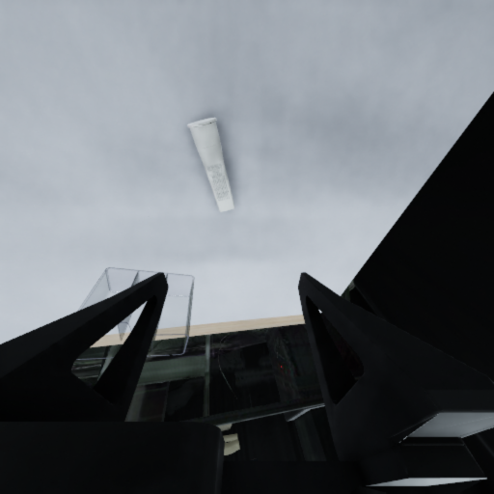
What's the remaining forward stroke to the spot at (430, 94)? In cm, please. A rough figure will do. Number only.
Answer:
15
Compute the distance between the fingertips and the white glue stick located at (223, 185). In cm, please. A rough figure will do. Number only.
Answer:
11
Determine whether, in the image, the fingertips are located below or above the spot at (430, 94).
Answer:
below
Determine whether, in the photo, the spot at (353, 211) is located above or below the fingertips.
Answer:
above
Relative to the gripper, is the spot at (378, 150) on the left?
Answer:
no
